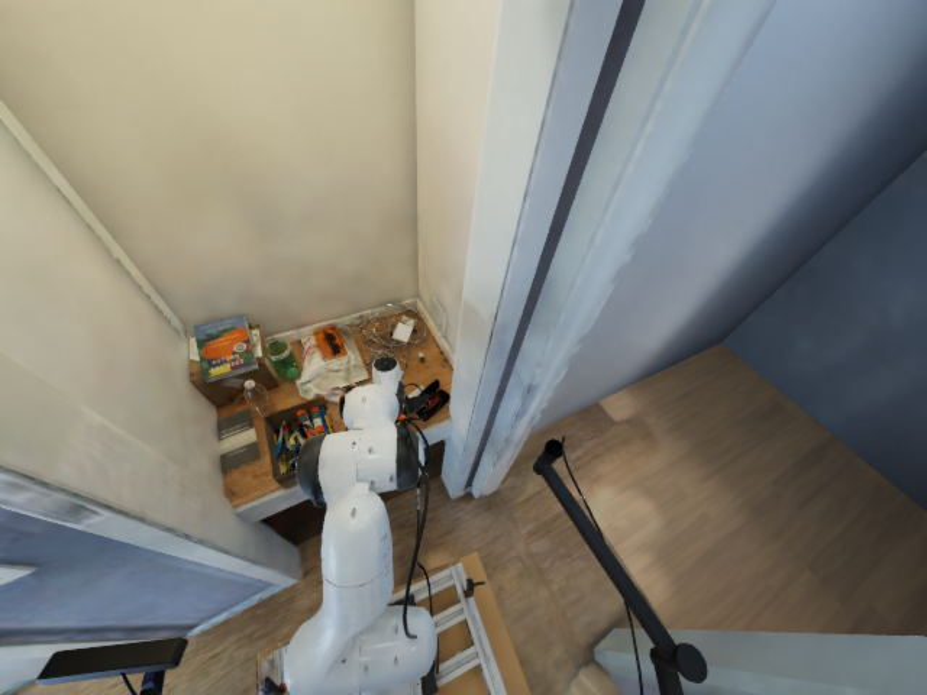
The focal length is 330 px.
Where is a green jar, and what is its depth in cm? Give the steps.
Location: (280, 365)
Endpoints: (273, 340), (293, 380)
Size in the image = sqrt((293 - 273)^2 + (380 - 340)^2) = 45 px
True size ≈ 17.2 cm
Depth = focal length * true size / size in the image = 330 * 17.2 / 45 = 126.1 cm
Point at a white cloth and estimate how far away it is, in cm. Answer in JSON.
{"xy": [317, 364], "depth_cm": 136.0}
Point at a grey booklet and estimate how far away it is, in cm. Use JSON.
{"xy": [238, 427], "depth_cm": 118.4}
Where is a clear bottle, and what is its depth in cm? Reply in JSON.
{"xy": [254, 396], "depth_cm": 110.4}
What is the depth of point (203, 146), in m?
0.864
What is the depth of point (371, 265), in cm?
136.5
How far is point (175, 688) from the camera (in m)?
1.272
